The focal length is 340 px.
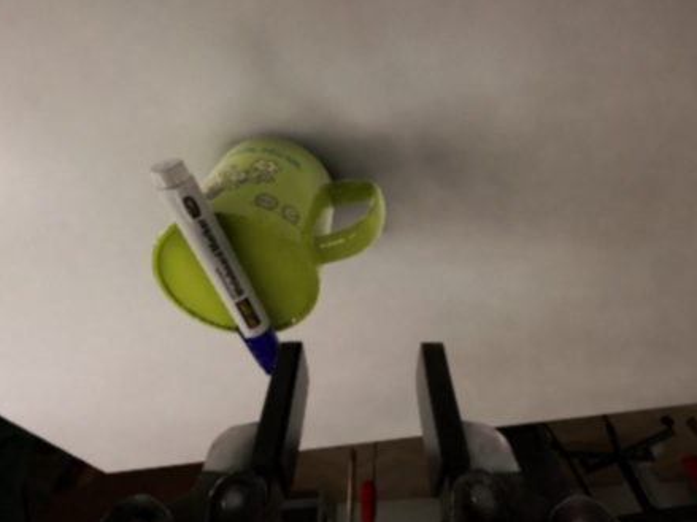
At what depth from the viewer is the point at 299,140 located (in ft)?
0.753

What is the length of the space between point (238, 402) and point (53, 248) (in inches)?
10.25

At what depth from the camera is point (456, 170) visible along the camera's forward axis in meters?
0.236

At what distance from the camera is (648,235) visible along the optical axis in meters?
0.261

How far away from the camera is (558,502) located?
1.558 ft

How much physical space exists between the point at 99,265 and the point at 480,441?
33.4 cm

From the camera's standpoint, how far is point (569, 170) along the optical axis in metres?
0.232

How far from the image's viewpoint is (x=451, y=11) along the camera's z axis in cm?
18.1

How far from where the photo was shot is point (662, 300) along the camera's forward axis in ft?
0.997

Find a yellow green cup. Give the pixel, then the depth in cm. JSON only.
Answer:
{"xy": [277, 184], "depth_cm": 18.4}

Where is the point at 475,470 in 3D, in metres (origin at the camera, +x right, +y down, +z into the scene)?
(0.029, 0.046, 0.074)

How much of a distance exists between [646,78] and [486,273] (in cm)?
16.5

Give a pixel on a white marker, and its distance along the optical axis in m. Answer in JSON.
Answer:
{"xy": [245, 310], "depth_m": 0.174}

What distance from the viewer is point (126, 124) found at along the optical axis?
9.05 inches

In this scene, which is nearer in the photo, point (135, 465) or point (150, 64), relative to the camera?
point (150, 64)

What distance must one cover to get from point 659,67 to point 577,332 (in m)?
0.242

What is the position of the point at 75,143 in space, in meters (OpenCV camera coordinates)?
(-0.180, -0.079, 0.240)

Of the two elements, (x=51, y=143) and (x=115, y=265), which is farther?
(x=115, y=265)

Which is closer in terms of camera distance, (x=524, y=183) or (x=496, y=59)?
(x=496, y=59)
